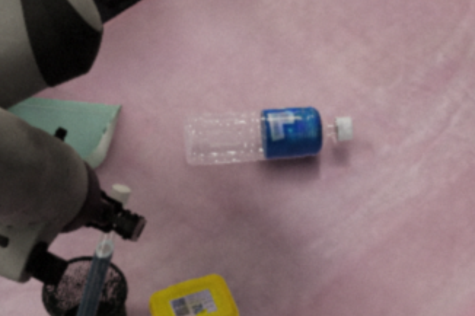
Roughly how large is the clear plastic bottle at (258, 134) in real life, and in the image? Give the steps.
Actual size ≈ 19.4 cm
Edges: (185, 139), (337, 130)
Apparent size = √((337 − 185)² + (139 − 130)²) = 152 px
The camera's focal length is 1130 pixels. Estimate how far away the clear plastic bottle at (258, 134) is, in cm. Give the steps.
Depth = focal length × actual size ÷ apparent size = 1130 × 19.4 ÷ 152 = 144.2 cm
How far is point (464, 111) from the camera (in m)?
1.527
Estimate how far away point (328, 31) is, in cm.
158.8
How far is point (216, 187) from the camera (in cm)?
142.2
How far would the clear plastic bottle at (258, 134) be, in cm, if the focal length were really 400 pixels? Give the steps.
Depth = focal length × actual size ÷ apparent size = 400 × 19.4 ÷ 152 = 51.1 cm
